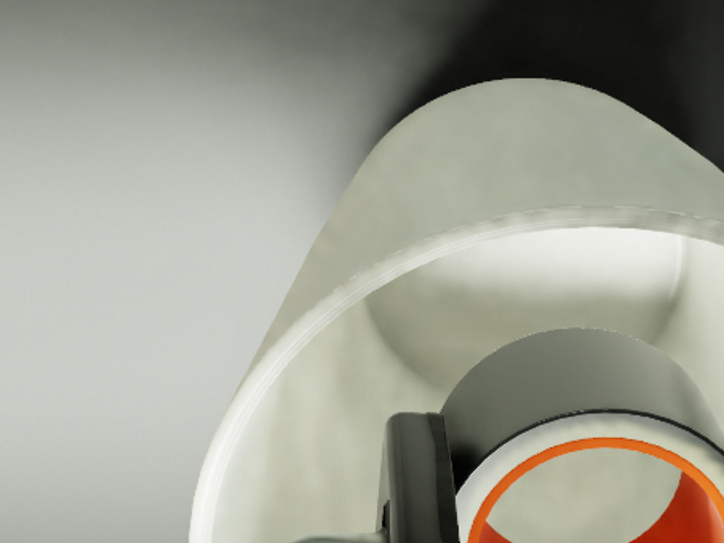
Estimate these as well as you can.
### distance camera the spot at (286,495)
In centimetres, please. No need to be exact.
21 centimeters

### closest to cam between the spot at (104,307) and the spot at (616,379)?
The spot at (616,379)

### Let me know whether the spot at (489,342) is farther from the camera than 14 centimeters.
Yes

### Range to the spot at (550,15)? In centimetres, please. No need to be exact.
25 centimeters

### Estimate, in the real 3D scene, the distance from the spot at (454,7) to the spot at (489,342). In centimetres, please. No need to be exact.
6 centimeters

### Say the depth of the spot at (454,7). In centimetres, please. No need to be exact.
25 centimeters

